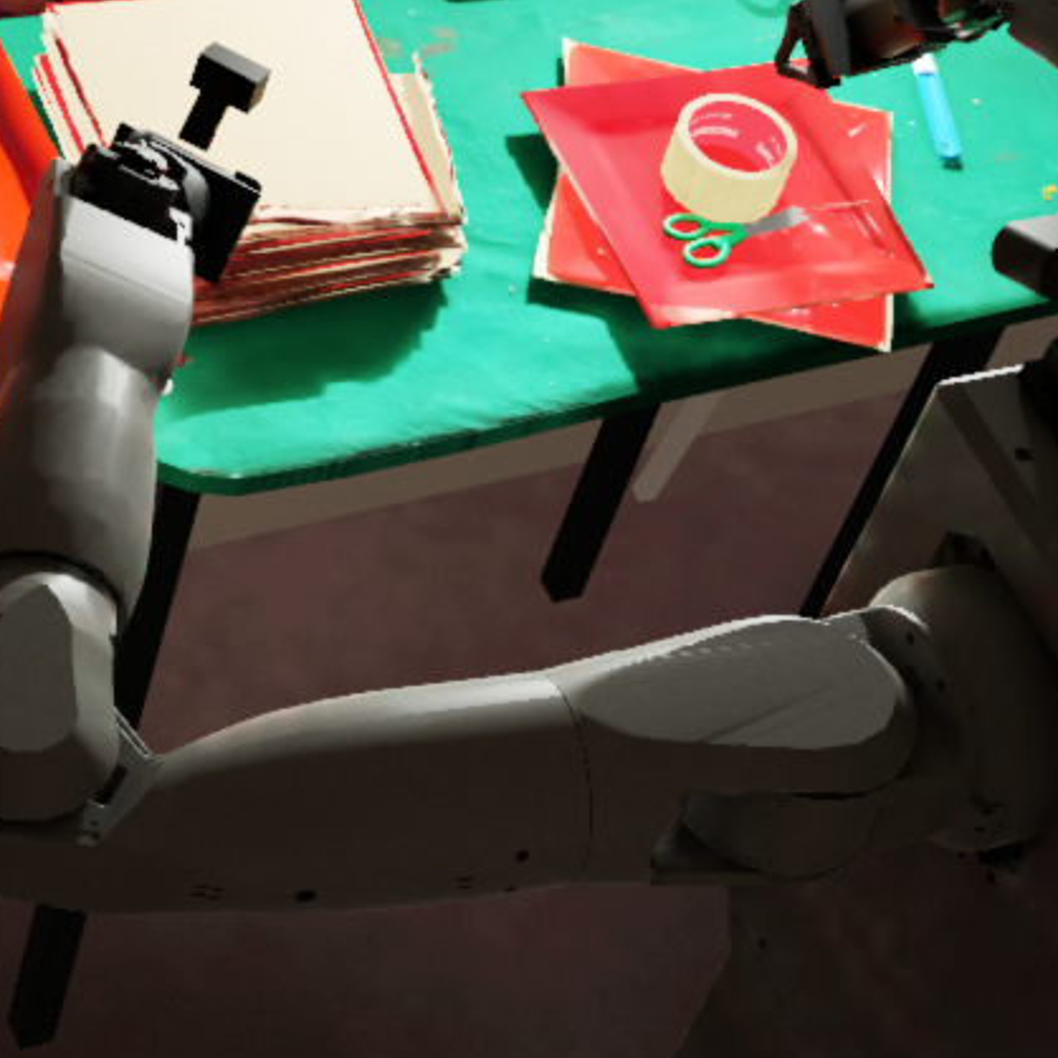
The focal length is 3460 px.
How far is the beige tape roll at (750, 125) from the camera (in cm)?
258.8
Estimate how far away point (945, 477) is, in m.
1.90
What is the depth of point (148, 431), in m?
1.93
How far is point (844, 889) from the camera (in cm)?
208.0
